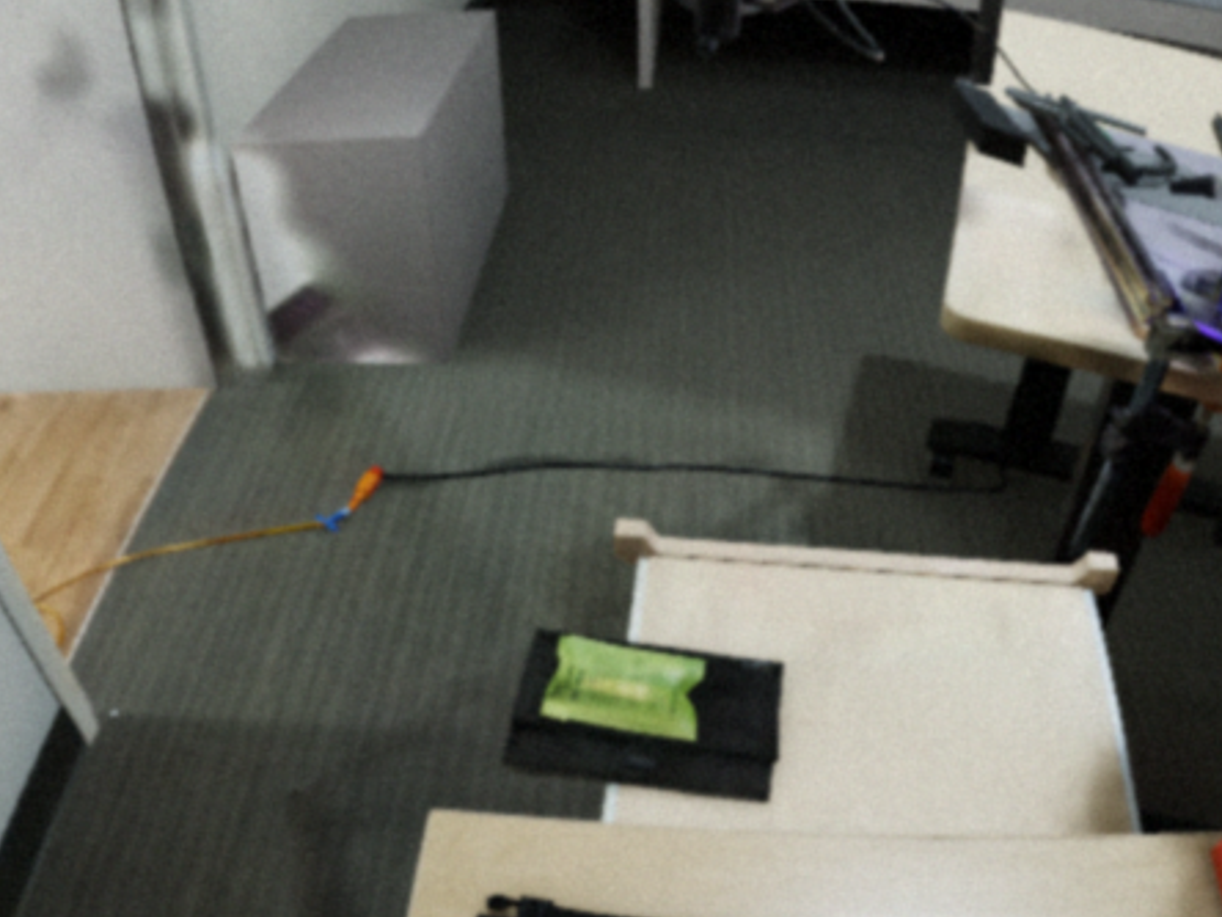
How long is the black pouch at (736,772), measured along its longest visible side?
Options: 8.2 cm | 17.0 cm

17.0 cm

What's the as-the-crow-flies distance from the green packet at (642,700) to the black pouch at (736,772)?
Options: 15.3 cm | 3.6 cm | 31.6 cm | 7.5 cm

7.5 cm

